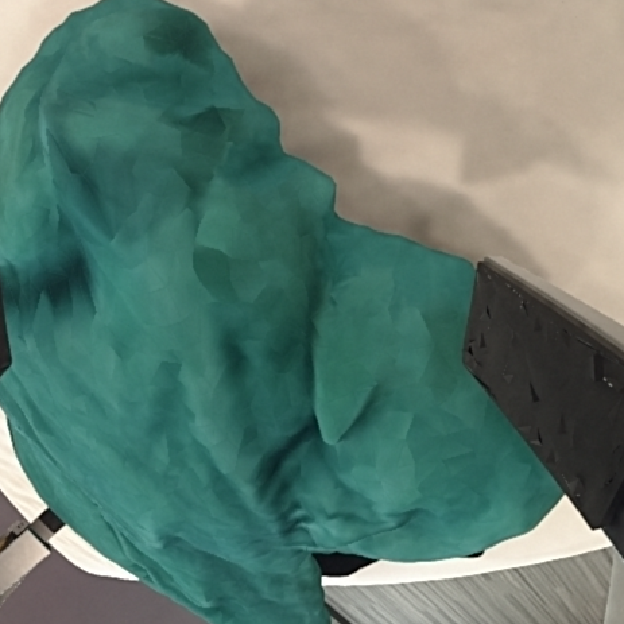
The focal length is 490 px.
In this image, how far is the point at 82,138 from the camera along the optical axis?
0.12 m

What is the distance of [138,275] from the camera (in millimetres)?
134

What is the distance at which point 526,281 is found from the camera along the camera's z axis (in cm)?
7.9

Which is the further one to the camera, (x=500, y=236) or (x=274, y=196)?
(x=500, y=236)

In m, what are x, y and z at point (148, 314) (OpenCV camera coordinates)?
(-0.048, 0.001, 0.139)

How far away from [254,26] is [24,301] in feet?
0.48

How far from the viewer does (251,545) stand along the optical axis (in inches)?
7.99

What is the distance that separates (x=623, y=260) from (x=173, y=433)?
0.19m

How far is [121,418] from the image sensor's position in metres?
0.16

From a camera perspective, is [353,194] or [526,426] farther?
[353,194]

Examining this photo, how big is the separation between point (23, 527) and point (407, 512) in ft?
1.33

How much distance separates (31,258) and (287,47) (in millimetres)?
132

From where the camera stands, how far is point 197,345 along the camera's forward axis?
0.14 meters

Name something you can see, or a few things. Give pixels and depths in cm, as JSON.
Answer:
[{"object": "green cloth", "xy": [281, 395], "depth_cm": 15.1}]

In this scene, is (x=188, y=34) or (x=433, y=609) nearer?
(x=188, y=34)

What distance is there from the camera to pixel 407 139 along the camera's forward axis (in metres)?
0.19

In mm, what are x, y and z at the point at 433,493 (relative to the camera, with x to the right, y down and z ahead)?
(42, 60, 153)

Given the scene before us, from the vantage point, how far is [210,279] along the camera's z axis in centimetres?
13.7
